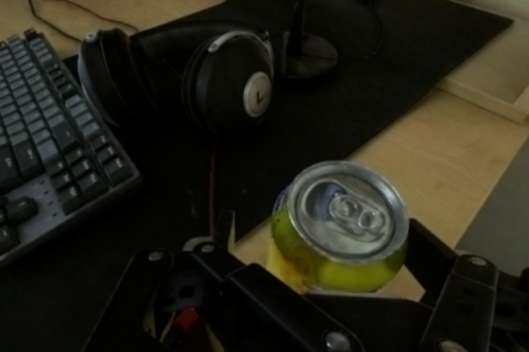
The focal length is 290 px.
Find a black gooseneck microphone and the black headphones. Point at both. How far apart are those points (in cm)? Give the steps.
Black gooseneck microphone: at (295, 66), depth: about 37.7 cm
Black headphones: at (111, 72), depth: about 26.2 cm
Offset in the image plane: about 19.2 cm
Depth offset = 37.7 - 26.2 = 11.5 cm
Straight-line distance = sqrt(offset in the image plane^2 + depth offset^2) = sqrt(19.2^2 + 11.5^2) = 22.4 cm
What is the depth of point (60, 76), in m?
0.349
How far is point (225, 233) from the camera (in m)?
0.126
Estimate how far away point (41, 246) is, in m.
0.250
